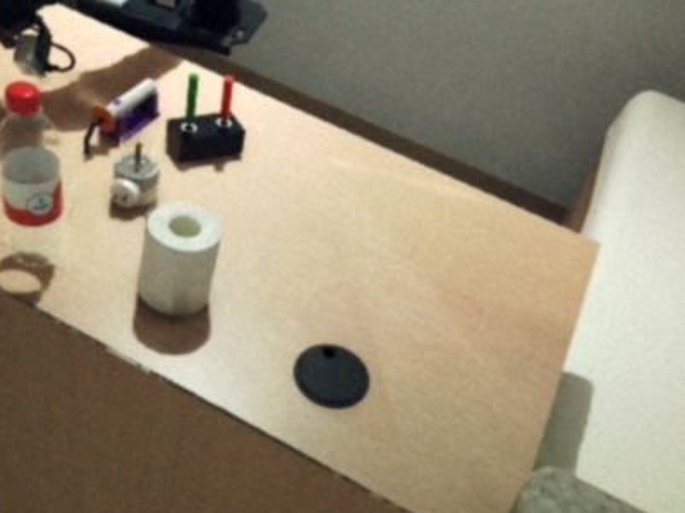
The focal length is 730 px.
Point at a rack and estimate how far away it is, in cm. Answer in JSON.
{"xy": [201, 134], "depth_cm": 97.6}
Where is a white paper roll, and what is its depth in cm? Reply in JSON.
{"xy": [189, 275], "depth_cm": 75.9}
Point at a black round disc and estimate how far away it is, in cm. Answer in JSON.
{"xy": [321, 373], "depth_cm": 77.7}
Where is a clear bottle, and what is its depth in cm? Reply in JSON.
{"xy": [23, 194], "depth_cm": 73.3}
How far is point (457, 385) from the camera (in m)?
0.807
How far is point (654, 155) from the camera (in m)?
1.678
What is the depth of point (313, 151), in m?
1.063
